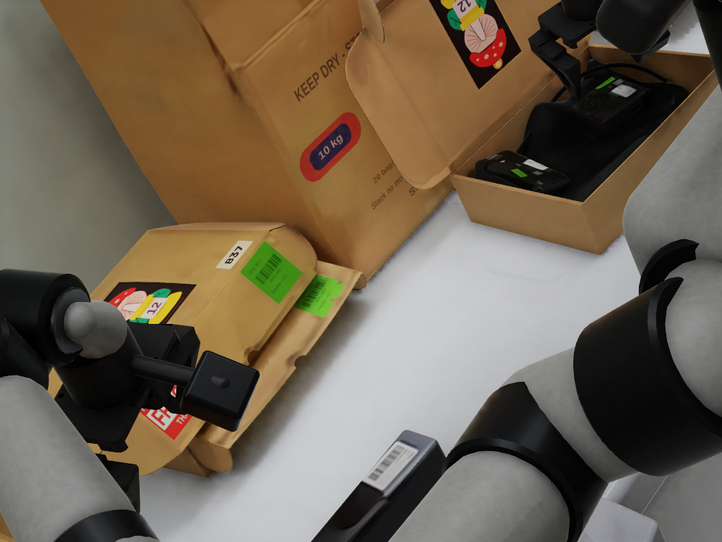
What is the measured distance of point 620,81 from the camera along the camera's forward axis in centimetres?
148.2

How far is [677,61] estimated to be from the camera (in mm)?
1445

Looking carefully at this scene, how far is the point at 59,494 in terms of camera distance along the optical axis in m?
0.649

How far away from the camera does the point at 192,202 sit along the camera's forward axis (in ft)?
5.133

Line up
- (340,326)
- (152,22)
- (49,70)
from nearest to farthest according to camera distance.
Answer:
(152,22), (340,326), (49,70)

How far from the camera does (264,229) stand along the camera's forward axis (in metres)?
1.384

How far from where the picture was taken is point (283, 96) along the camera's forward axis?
1347 mm

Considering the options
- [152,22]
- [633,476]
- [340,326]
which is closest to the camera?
[633,476]

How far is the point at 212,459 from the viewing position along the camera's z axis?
1.291 metres

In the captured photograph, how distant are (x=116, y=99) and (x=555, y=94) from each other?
0.526 m

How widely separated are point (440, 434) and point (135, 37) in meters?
0.545

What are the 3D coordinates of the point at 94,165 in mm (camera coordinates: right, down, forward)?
(-347, -138, 1647)

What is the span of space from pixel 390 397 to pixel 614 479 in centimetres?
57.8

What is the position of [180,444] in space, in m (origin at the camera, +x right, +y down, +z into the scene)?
(-0.176, 0.170, 1.235)

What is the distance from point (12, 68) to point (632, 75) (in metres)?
0.755

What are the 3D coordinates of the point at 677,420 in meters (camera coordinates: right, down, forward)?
(0.164, 0.077, 0.651)

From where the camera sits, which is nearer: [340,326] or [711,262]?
[711,262]

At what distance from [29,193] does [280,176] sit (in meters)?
0.387

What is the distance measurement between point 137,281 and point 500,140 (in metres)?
0.451

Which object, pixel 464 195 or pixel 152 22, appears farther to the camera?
pixel 464 195

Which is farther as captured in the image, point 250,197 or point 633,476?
point 250,197

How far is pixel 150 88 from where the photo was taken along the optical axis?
4.706 feet

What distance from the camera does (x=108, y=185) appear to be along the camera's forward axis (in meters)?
1.666
